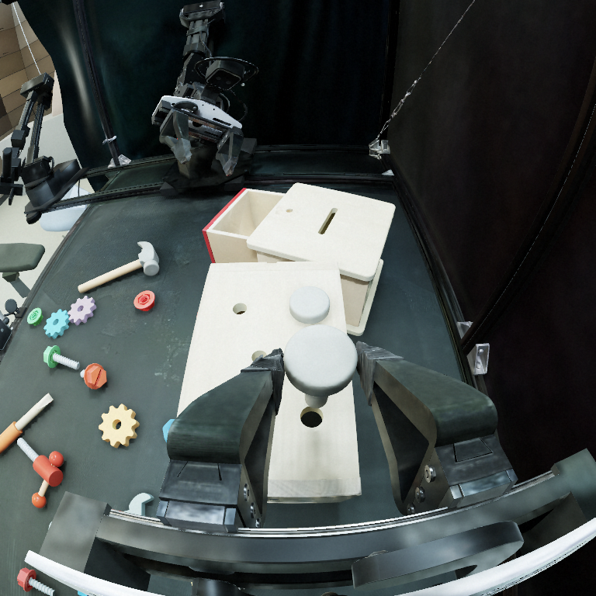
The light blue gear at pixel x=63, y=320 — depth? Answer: 39.9 centimetres
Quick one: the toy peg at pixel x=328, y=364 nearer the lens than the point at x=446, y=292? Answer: yes
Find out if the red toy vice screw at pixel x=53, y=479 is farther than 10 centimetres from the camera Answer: yes
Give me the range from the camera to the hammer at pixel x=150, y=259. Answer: 45.9 centimetres
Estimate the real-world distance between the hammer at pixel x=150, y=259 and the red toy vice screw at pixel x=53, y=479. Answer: 35.6 centimetres
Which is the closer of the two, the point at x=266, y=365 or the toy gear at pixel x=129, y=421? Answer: the point at x=266, y=365
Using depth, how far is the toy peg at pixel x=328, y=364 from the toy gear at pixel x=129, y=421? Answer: 29.5 centimetres
